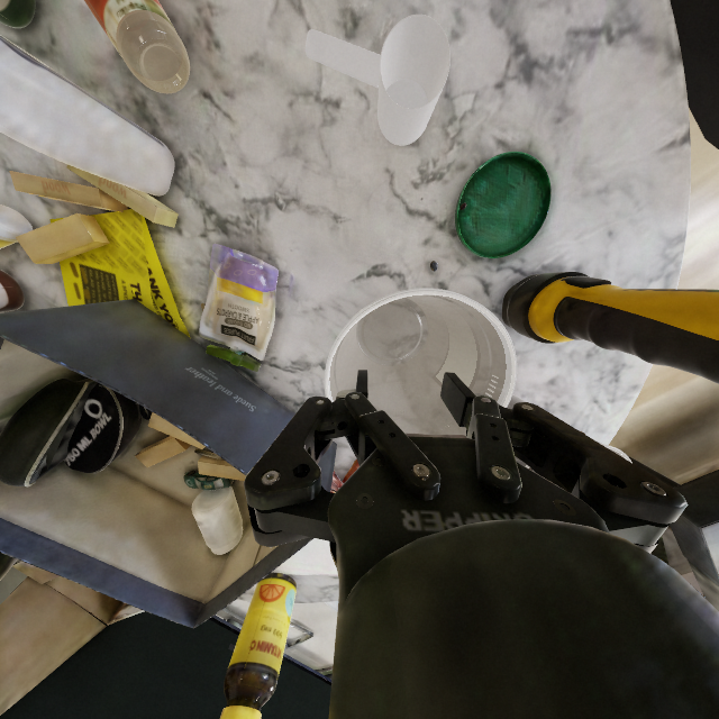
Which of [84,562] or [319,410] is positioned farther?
[84,562]

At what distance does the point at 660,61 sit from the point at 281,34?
1.010 feet

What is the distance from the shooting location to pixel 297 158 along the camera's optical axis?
0.208m

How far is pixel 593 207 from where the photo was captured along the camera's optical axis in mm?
217

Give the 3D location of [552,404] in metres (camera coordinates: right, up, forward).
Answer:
(0.257, -0.061, 0.297)

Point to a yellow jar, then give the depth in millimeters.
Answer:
(275,595), 409 millimeters

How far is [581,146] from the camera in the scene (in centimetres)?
20.1

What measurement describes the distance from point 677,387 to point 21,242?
6.942ft

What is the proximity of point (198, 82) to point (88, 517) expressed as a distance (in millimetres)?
508

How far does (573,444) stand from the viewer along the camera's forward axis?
0.091 m

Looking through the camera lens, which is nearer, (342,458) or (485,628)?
(485,628)

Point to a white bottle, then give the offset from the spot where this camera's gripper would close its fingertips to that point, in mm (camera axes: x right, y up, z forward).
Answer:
(82, 142), offset (-210, 154, -31)

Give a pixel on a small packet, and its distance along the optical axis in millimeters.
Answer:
[235, 311], 233 millimeters

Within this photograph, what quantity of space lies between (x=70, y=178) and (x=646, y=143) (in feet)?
1.769

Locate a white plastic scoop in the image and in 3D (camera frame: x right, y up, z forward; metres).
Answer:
(418, 54), at (0.044, 0.226, 0.165)

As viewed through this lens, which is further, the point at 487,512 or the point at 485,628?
the point at 487,512

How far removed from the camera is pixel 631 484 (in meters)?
0.073

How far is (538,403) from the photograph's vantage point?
0.297 metres

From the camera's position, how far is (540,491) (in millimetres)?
73

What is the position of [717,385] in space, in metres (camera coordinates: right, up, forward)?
(1.758, -0.130, 1.093)

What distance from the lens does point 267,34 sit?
7.07 inches
